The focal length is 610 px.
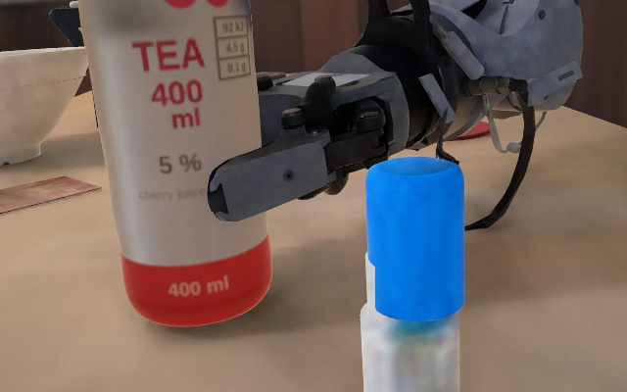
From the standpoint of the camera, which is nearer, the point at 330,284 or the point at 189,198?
the point at 189,198

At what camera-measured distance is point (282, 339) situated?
0.769ft

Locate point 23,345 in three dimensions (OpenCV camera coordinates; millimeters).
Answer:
(-117, 60, 244)

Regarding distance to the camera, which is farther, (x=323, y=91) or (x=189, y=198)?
(x=323, y=91)

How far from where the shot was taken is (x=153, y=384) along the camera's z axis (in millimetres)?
211

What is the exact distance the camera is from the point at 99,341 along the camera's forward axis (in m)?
0.243

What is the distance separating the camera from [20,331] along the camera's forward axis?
0.255 metres

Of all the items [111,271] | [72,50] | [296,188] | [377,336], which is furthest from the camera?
[72,50]

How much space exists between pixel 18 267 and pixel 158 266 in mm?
140

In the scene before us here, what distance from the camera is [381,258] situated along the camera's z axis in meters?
0.147

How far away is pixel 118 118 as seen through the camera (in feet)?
0.706

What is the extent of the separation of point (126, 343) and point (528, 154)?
0.228m

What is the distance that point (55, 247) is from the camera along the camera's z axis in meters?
0.351

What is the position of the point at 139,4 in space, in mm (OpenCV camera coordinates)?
(-57, -63, 200)

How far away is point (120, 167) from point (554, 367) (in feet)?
0.551

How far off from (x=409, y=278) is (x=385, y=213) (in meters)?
0.017

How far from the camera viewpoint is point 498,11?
35.2cm
